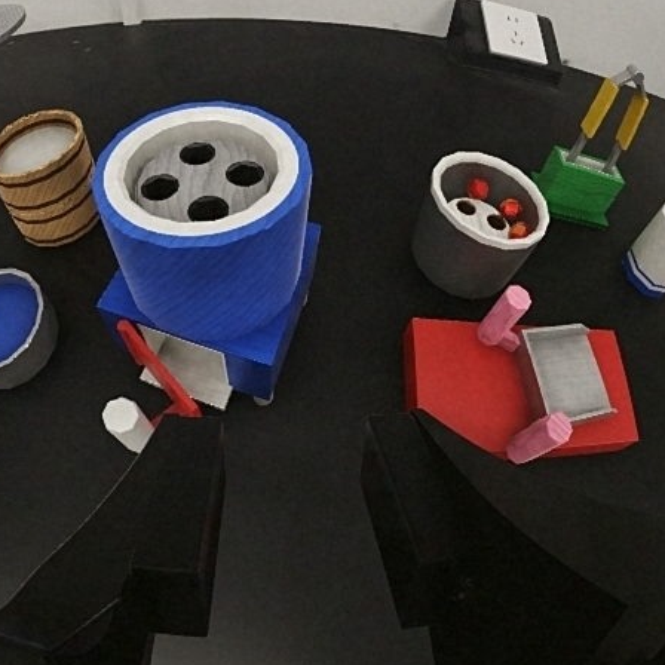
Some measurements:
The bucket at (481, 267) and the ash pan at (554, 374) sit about 8 centimetres from each other.
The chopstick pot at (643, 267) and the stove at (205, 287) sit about 35 centimetres from each other.
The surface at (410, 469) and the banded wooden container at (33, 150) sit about 30 centimetres from each other.
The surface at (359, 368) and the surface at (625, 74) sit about 30 centimetres from each other.
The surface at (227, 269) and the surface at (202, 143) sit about 7 centimetres from each other.
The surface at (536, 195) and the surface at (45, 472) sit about 35 centimetres from each other.
